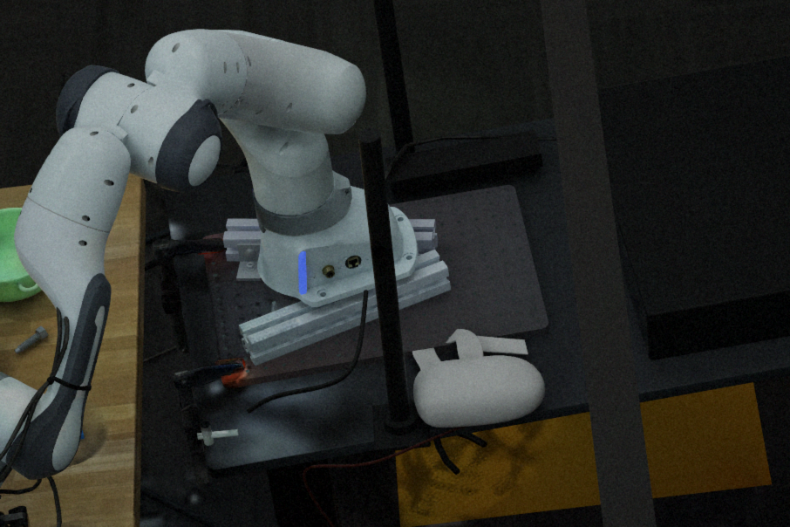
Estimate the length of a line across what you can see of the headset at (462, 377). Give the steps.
Actual span ≈ 16.9 cm
Opposite edges: (414, 381), (539, 372)
Span in pixels = √((539 - 414)² + (381 - 372)²) = 125 px
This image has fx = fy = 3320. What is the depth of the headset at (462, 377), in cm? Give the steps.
Distance = focal length · actual span / span in pixels = 3320 · 16.9 / 125 = 448.9 cm
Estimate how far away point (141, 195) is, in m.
4.89
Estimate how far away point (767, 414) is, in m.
5.48
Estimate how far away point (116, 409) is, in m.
4.57
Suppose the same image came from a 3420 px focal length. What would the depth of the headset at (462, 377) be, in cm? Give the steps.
Distance = focal length · actual span / span in pixels = 3420 · 16.9 / 125 = 462.4 cm
